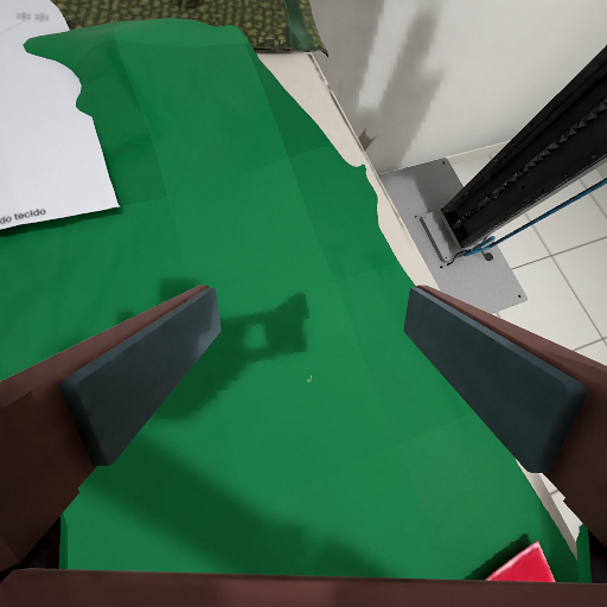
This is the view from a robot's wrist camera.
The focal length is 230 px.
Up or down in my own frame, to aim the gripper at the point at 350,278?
In the gripper's frame, pointing straight at the point at 350,278 requires the gripper to move down.
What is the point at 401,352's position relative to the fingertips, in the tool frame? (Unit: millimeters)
The fingertips need to go 81 millimetres right, 74 millimetres down and 76 millimetres forward.
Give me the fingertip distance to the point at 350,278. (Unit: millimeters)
113 millimetres away.
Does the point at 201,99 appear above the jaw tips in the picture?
Yes.
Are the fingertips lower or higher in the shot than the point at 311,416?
In the shot, the fingertips appear higher than the point at 311,416.
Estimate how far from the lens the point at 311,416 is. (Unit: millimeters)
186 millimetres from the camera.
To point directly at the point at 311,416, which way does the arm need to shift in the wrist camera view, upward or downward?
That's a move down.
